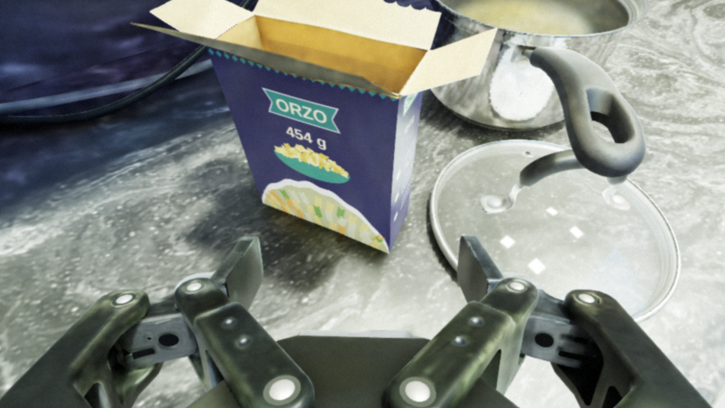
**Question:** Find the distance between the blue pasta box at pixel (296, 67) and the camera. No need to be exact.
**Answer:** about 15 cm

**Question:** How far does the black power cord at pixel (172, 74) lie from the point of view of this shot? No need to be exact.
**Answer:** about 37 cm

**Question:** Estimate how far from the lens the spot at (317, 47) is. No need to be exact.
**Answer:** about 21 cm

